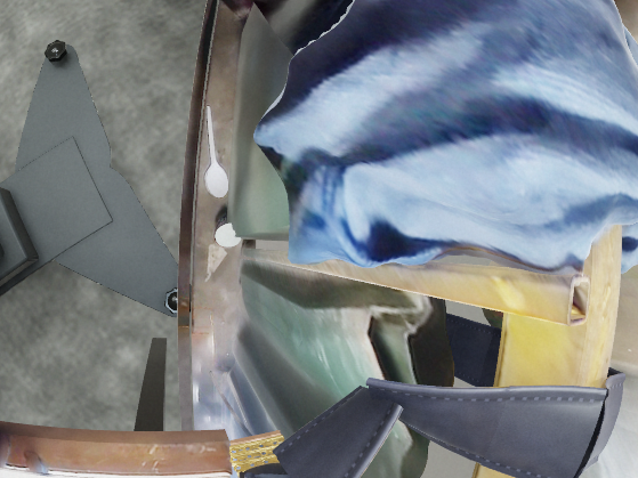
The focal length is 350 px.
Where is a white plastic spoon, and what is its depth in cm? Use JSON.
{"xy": [217, 189], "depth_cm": 54.0}
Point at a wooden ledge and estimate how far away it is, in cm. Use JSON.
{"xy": [206, 330], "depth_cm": 55.0}
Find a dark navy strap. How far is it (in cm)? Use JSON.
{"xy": [495, 434], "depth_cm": 7.6}
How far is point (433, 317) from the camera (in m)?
0.135
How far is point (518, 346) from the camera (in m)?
0.089
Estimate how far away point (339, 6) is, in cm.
14.0
